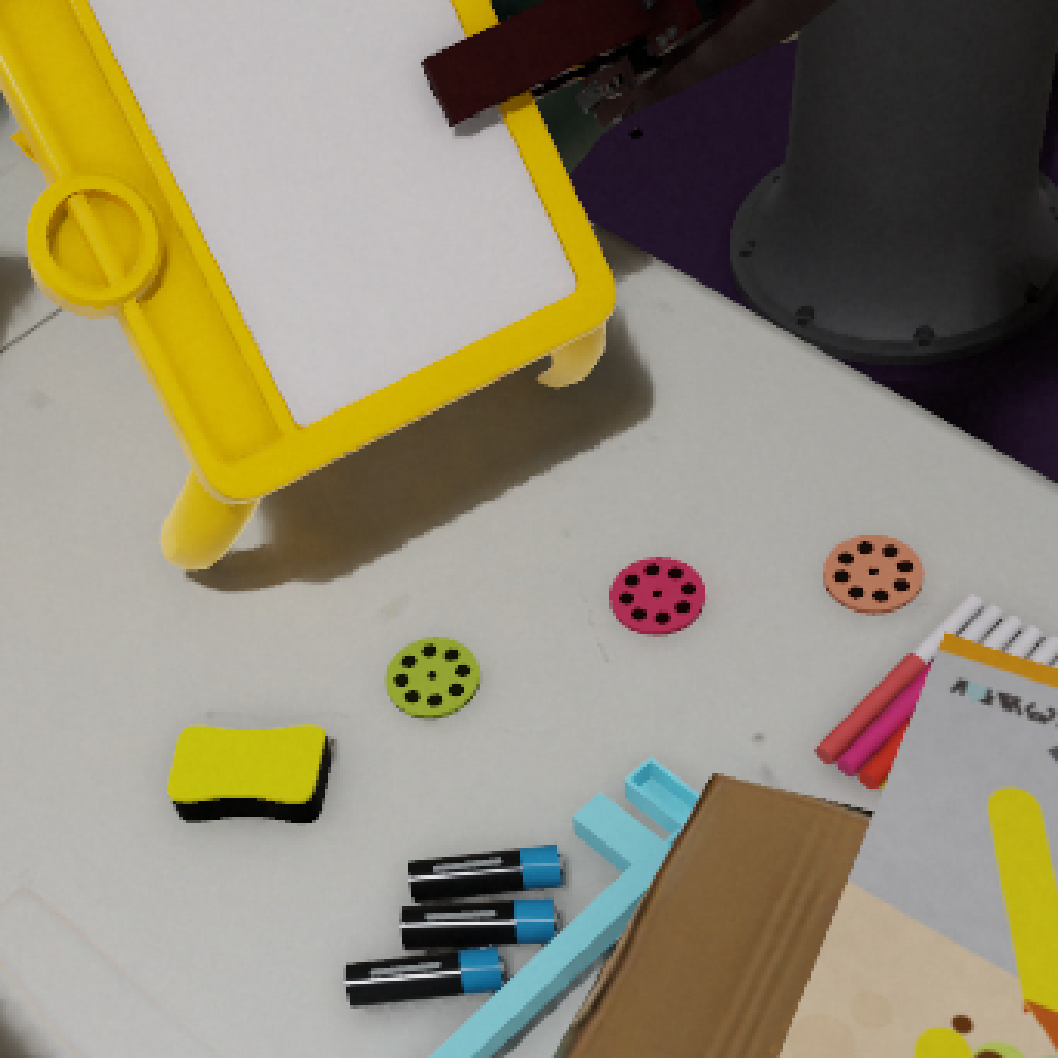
Do you know how wide the green slide disc at [416, 666] is? [m]

0.033 m

How far does the camera sit from the yellow drawing board at [323, 187]? [m]

0.528 m

